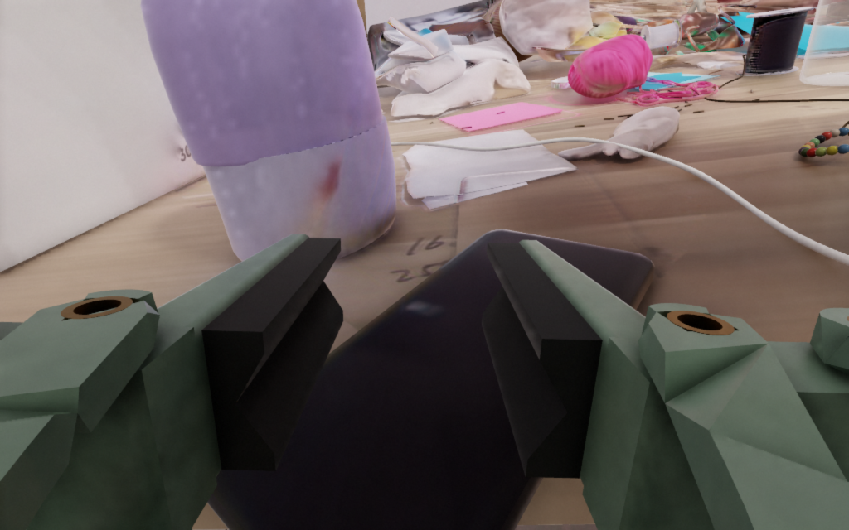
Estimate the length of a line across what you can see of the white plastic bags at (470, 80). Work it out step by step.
Actual size ≈ 23.4 cm
Opposite edges: (382, 64), (528, 92)
Size in pixels = √((528 − 382)² + (92 − 64)²) = 149 px
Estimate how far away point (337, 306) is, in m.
0.10
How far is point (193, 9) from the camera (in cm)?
16.8
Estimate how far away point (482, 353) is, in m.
0.14
